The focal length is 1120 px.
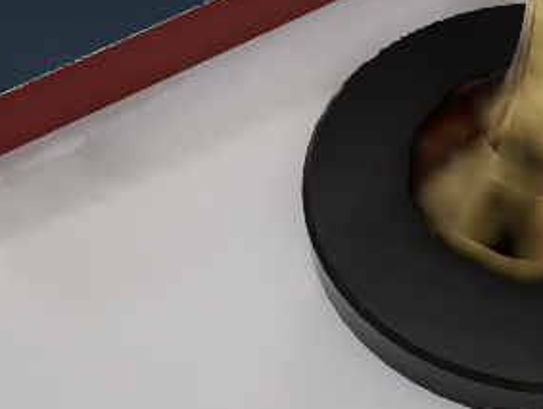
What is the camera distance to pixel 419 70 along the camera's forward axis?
13.47 inches

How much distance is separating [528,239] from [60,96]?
157 millimetres

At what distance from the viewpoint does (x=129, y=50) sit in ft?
1.18

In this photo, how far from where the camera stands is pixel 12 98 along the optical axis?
352 millimetres

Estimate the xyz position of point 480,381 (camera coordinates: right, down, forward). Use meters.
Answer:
(0.052, 0.044, 0.283)

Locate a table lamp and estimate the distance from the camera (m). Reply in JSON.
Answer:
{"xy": [478, 189], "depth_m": 0.297}

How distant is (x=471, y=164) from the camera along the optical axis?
30.0 centimetres

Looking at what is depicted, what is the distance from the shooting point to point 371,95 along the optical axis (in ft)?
1.11

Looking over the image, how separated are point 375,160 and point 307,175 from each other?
2.0cm

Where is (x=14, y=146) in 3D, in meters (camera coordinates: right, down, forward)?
(-0.085, -0.019, 0.367)

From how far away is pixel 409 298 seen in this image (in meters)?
0.30

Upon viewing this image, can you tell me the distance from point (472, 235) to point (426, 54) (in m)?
0.07

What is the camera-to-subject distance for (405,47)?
0.35 m

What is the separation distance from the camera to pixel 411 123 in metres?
0.33

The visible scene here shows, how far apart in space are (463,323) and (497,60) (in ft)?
0.30
